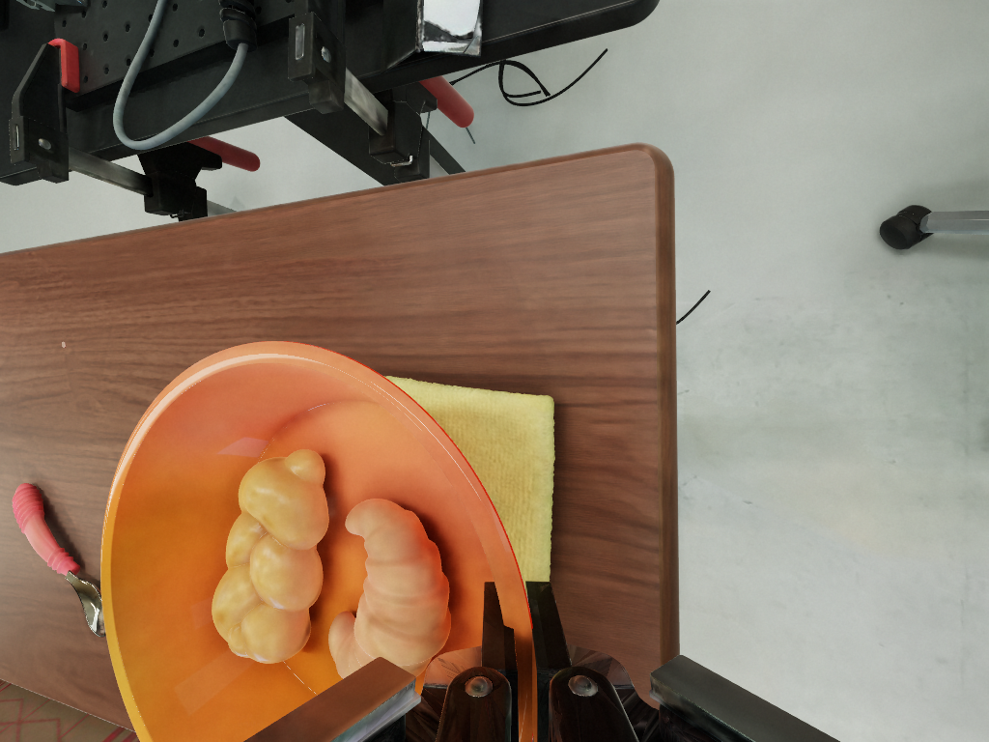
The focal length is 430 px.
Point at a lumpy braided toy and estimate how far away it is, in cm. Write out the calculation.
Position in the image: (256, 614)
Opposite edges: (251, 658), (301, 449)
Apparent span = √((301 − 251)² + (658 − 449)²) = 215 px
True span ≈ 7.5 cm
Distance from the camera = focal length × true span / apparent span = 430 × 7.5 / 215 = 15.0 cm
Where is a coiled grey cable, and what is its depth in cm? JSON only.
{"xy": [125, 88], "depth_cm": 30.3}
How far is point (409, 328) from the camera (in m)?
0.218
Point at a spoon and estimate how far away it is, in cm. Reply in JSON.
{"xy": [28, 499], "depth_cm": 30.9}
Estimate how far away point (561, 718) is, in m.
0.070
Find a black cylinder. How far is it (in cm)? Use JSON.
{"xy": [240, 30], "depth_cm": 26.2}
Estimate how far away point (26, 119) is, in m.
0.309
